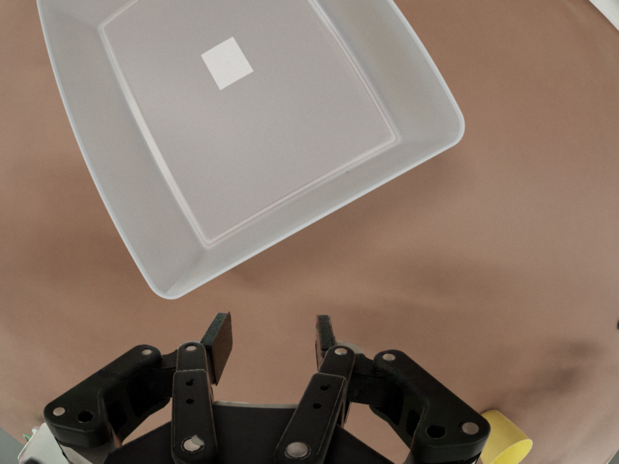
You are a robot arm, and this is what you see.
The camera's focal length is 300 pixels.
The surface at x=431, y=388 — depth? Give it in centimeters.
8.6
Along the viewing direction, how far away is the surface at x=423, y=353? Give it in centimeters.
31.9
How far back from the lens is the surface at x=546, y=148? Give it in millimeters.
281
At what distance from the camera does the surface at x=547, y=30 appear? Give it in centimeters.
25.1
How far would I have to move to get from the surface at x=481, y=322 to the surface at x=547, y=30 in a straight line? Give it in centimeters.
40.4
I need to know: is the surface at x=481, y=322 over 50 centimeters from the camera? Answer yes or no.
no
